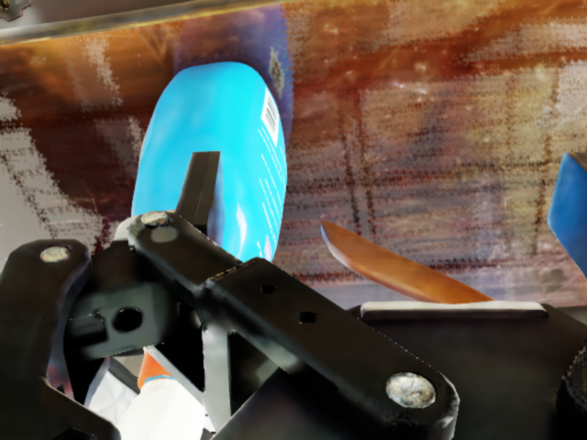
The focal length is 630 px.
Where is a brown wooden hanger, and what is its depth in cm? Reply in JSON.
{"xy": [429, 281], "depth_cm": 38.0}
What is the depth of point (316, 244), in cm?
55.8
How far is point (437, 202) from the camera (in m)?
0.51
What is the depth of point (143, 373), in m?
0.31
